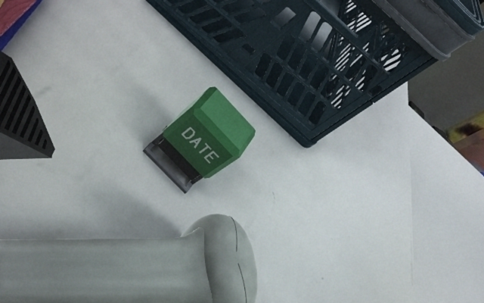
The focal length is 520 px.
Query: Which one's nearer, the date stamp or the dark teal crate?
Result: date stamp
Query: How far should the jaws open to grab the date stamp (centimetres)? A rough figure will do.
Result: 4
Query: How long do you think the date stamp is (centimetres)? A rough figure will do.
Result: 7
